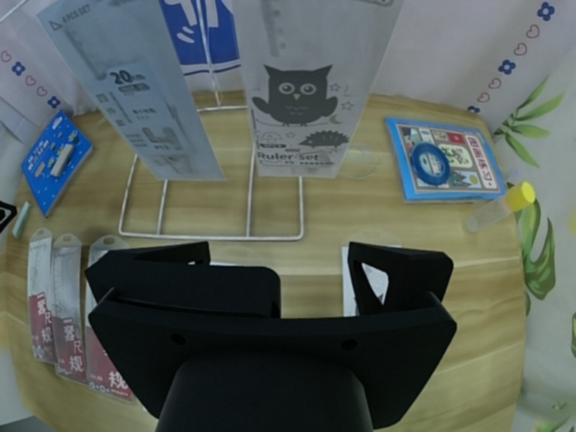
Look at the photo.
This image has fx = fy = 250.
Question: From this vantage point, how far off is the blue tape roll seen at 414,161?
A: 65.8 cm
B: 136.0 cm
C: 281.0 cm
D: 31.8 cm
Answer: D: 31.8 cm

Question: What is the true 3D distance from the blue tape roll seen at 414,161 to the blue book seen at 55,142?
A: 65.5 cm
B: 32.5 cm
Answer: A: 65.5 cm

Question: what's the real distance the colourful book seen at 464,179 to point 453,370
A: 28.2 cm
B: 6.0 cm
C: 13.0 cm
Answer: A: 28.2 cm

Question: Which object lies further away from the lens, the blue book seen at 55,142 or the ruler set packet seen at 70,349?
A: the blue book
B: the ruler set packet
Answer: A: the blue book

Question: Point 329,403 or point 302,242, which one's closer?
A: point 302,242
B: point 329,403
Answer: B: point 329,403

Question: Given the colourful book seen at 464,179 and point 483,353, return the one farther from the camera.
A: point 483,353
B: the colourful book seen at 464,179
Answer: B: the colourful book seen at 464,179

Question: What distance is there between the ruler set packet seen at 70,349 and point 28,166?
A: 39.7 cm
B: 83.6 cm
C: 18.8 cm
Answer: A: 39.7 cm

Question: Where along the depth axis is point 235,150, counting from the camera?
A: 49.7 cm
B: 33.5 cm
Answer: B: 33.5 cm

